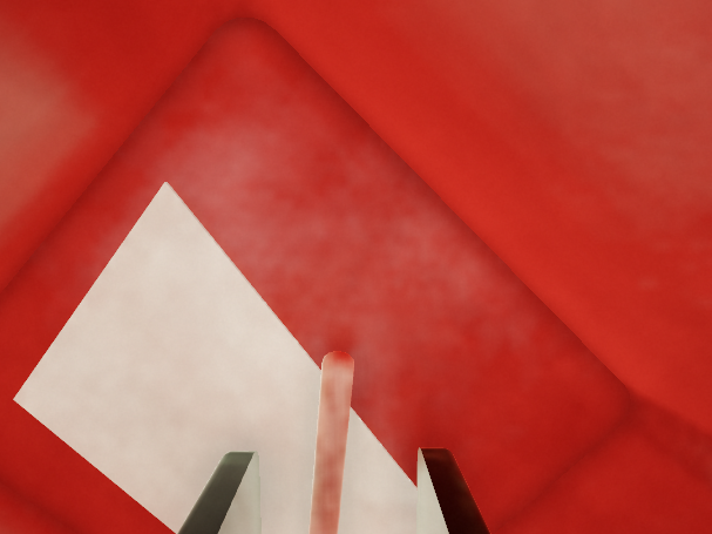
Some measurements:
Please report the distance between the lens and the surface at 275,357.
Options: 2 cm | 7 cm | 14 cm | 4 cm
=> 7 cm
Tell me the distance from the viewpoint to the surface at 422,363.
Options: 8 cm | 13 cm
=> 8 cm
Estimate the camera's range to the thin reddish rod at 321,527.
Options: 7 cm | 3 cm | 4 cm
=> 7 cm
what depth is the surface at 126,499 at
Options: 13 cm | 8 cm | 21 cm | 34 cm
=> 8 cm
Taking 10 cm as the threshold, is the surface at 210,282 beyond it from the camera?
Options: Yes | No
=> No
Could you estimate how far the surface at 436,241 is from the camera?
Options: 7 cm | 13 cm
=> 7 cm
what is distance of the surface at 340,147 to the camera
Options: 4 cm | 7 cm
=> 7 cm
